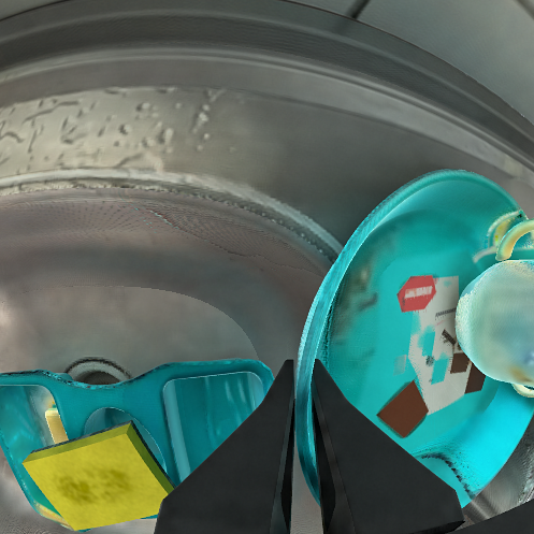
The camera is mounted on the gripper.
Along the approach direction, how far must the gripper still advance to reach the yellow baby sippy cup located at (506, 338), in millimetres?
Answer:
5 millimetres forward.
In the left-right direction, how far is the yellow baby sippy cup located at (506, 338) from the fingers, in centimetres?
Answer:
Approximately 10.0 centimetres right.
